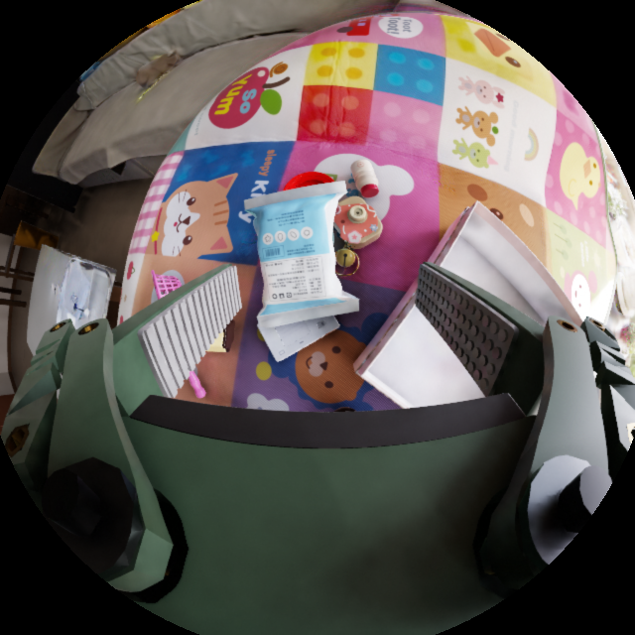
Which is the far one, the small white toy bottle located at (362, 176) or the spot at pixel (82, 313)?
Checking the small white toy bottle located at (362, 176) against the spot at pixel (82, 313), the farther from the camera turns out to be the spot at pixel (82, 313).
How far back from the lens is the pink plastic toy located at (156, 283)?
The depth of the pink plastic toy located at (156, 283) is 20.1 centimeters.
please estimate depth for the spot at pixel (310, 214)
Relative to the camera, the spot at pixel (310, 214) sits at a depth of 16.7 centimeters.
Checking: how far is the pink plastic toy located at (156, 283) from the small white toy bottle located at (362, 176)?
The actual distance between the pink plastic toy located at (156, 283) and the small white toy bottle located at (362, 176) is close to 25.2 centimeters.
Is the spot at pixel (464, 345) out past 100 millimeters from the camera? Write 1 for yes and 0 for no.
0
